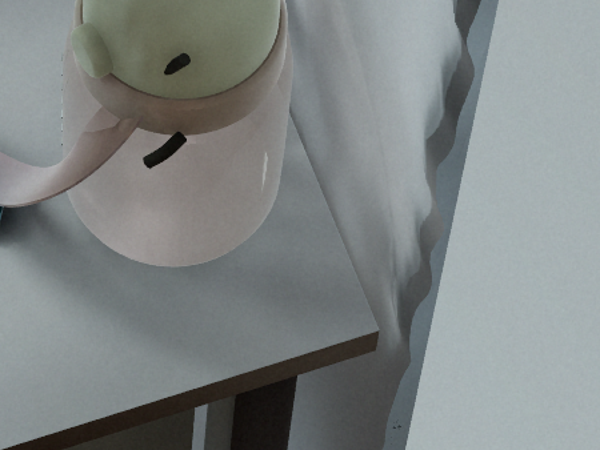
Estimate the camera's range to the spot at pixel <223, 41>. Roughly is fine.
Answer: Looks like 1.4 m.
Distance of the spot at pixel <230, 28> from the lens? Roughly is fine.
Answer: About 1.4 m from the camera.
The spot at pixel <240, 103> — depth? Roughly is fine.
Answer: Approximately 1.4 m.
